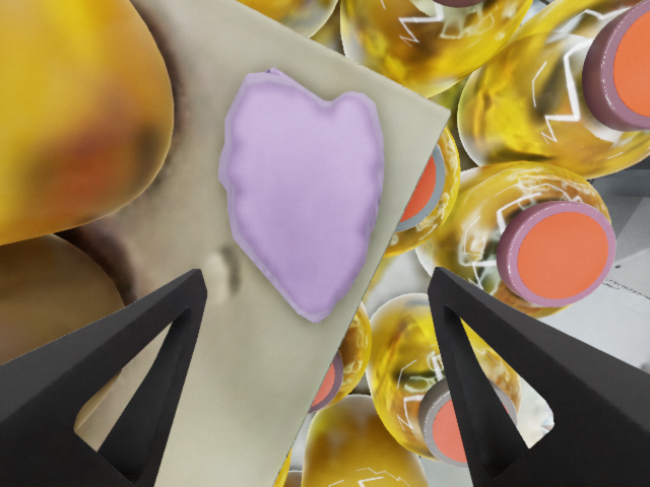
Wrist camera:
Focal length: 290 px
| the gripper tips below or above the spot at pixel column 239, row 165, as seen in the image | Below. |
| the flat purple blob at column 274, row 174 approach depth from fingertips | 5.5 centimetres. |
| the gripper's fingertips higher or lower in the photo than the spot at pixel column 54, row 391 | Higher. |
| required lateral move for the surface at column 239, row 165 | Left. |
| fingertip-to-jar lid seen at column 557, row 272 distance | 17.7 centimetres. |
